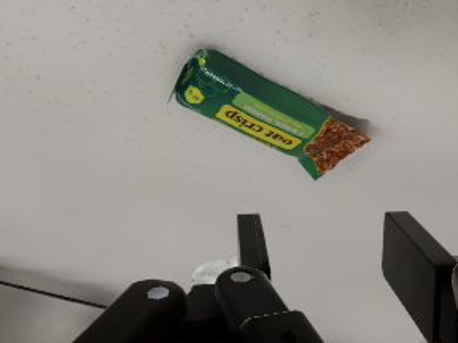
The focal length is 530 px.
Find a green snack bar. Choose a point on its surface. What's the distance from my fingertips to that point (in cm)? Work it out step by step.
Where the fingertips would meet: pixel (319, 241), depth ≈ 16.6 cm
Green snack bar: pixel (247, 104), depth ≈ 32.8 cm
Ahead = object depth - fingertip depth = 32.8 - 16.6 = 16.2 cm
Right of the fingertips ≈ -1.9 cm
Down from the fingertips ≈ -5.3 cm
Total distance = sqrt(ahead^2 + right^2 + down^2) = sqrt(16.2^2 + (-1.9)^2 + (-5.3)^2) = 17.2 cm
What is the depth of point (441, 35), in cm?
29.6
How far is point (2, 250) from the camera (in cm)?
61.5
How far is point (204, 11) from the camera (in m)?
0.31
